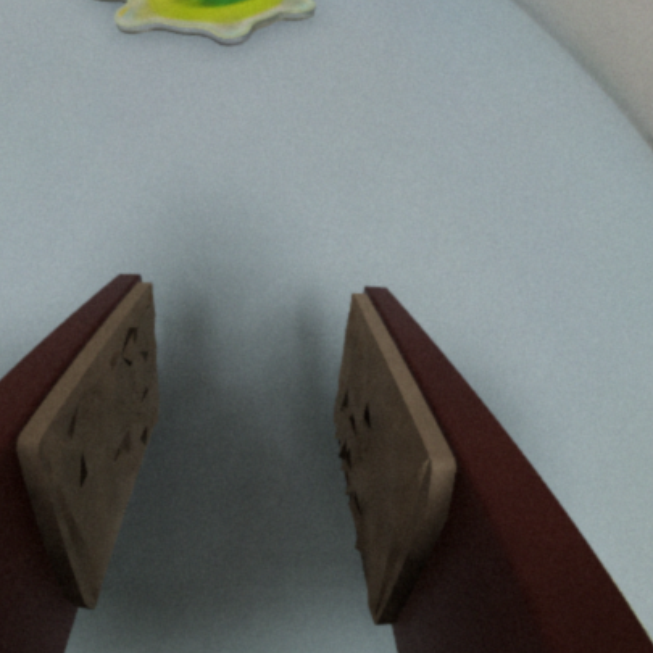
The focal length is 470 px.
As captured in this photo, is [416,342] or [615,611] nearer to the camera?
[615,611]

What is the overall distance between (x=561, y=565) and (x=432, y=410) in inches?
0.71

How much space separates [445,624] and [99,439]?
0.04 meters

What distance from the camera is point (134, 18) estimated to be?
0.12 metres

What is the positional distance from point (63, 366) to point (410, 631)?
40 mm

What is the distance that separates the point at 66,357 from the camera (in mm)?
39

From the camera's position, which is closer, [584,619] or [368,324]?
[584,619]

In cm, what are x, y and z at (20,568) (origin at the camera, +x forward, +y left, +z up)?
(2.7, 2.3, -1.8)

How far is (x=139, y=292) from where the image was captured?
2.31 inches

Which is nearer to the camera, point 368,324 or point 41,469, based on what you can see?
point 41,469

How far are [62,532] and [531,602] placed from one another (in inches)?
1.37

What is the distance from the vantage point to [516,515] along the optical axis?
0.088 feet

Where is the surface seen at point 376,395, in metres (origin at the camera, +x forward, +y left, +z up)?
(0.049, -0.005, -0.007)

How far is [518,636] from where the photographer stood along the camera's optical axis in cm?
2.1

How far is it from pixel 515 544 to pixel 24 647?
37mm

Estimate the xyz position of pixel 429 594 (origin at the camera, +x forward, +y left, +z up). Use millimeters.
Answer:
(34, -9, -22)

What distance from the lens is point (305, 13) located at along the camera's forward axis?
124 millimetres

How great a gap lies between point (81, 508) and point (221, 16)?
14.0 cm

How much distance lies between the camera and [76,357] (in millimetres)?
41

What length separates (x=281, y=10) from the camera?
12.2cm

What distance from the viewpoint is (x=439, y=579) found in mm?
32
